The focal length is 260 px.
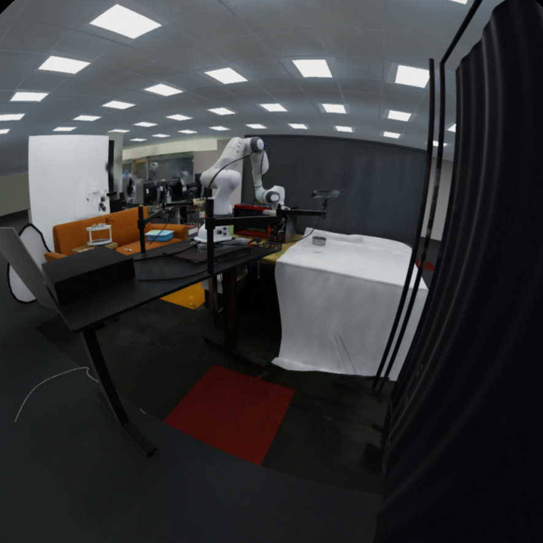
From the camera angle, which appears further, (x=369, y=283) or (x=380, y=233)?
(x=380, y=233)

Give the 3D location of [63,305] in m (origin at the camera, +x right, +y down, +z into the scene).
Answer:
(-0.769, 0.117, 0.754)

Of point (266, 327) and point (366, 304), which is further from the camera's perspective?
point (266, 327)

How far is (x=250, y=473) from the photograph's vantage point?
0.996 metres

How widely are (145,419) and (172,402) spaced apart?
207mm

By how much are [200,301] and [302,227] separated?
128.5cm

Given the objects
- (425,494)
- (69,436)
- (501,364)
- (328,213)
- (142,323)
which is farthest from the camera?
(328,213)

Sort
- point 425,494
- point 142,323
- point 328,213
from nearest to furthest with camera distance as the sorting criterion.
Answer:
point 425,494 < point 142,323 < point 328,213

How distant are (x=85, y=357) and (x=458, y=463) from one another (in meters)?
2.261

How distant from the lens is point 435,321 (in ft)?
3.421

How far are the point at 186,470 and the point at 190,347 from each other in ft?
3.435

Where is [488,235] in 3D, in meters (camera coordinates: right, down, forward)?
(0.645, -0.112, 0.593)

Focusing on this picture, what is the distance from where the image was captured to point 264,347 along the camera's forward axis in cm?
201.0

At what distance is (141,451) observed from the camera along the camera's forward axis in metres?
1.019

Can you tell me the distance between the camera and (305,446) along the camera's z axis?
1169 mm

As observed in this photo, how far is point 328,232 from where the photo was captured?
2430 millimetres

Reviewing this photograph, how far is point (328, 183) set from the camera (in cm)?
233.1

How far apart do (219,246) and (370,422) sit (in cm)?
135.6

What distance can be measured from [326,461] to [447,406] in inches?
28.97

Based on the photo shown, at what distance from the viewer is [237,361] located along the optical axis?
5.978 feet

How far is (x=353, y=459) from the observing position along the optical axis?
1.074m

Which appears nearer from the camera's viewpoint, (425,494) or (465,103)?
(425,494)

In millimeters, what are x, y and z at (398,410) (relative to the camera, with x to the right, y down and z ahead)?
(709, 769, 1204)
